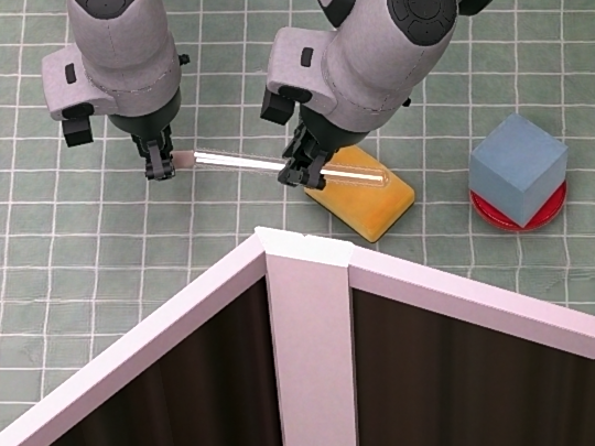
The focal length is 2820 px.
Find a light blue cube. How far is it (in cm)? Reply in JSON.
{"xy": [497, 173], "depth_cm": 280.0}
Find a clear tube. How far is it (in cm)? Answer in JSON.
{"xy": [222, 163], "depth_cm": 281.0}
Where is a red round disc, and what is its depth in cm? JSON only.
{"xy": [544, 215], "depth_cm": 285.2}
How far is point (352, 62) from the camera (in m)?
2.561
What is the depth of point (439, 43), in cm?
251.4
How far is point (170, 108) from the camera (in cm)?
268.1
